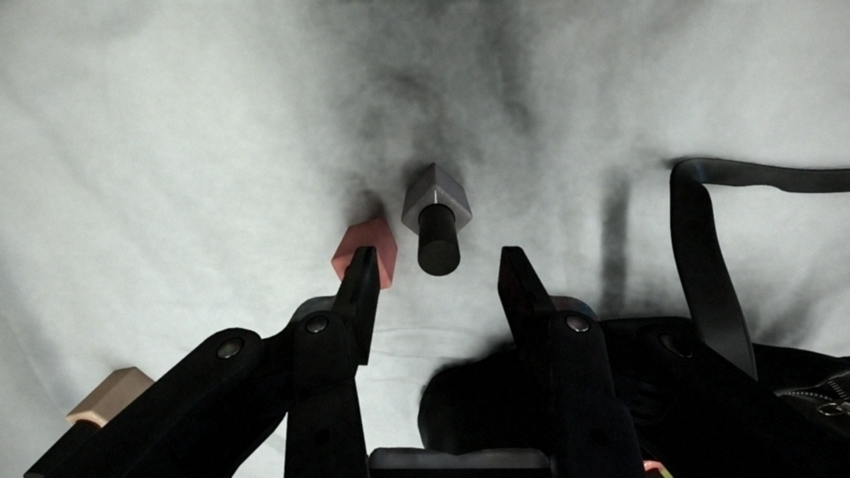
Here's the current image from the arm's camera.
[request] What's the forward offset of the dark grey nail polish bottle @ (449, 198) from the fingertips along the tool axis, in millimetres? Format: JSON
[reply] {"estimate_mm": 35}
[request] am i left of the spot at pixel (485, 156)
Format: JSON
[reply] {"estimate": true}
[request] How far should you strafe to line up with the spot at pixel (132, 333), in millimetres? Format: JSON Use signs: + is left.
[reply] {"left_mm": 246}
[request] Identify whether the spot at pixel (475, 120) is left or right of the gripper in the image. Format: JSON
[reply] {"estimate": "right"}
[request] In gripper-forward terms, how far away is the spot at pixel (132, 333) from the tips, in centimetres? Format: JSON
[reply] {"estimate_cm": 8.0}
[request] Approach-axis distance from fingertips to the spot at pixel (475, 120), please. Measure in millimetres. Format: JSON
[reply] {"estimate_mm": 78}
